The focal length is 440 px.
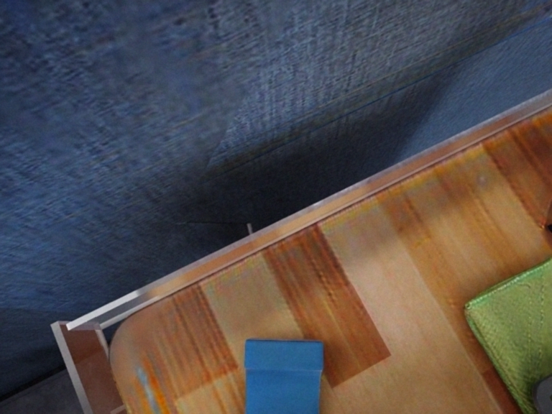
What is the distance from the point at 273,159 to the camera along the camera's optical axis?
0.295 m

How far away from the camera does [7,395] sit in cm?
65.3

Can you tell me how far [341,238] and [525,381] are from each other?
3.75 inches

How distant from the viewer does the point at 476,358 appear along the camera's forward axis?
0.191 metres

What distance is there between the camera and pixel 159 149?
0.208 meters

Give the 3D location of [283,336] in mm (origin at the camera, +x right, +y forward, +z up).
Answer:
(3, 194, -58)

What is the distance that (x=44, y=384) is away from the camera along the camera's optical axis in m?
0.707

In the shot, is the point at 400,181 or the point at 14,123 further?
the point at 400,181

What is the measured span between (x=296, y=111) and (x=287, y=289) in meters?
0.101

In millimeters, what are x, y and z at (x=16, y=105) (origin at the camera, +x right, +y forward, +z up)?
(-82, 139, 32)

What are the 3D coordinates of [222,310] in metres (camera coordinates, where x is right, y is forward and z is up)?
(-0.024, 0.197, -0.046)

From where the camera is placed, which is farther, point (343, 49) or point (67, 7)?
point (343, 49)

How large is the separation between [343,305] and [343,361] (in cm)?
2.4

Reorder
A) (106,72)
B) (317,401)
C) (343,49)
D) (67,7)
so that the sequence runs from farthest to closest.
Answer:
(343,49) > (317,401) > (106,72) > (67,7)

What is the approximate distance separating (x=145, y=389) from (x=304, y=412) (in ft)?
0.226

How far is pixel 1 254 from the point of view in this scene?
229 millimetres

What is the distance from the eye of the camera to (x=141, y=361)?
0.191 m

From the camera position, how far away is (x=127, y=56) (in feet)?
0.468

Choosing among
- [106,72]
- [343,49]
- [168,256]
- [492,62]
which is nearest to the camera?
[106,72]

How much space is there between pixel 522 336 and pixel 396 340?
0.170ft

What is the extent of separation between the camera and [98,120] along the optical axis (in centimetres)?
16.6

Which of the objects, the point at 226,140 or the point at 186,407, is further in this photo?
the point at 226,140

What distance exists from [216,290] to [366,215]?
7.9 cm
